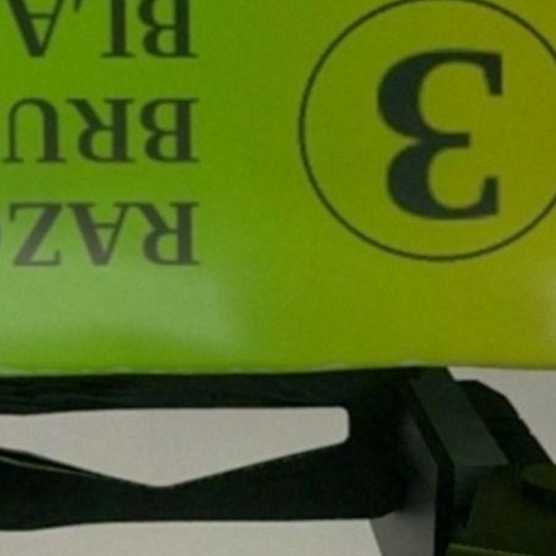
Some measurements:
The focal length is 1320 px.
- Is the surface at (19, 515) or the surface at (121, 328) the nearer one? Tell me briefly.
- The surface at (121, 328) sits closer.
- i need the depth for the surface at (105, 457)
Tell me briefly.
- Maybe 547 millimeters.
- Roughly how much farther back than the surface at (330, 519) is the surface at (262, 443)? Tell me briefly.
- Close to 409 millimeters.
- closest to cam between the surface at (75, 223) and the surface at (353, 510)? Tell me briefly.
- The nearer one is the surface at (75, 223).
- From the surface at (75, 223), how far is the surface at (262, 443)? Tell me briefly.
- Roughly 442 millimeters in a straight line.
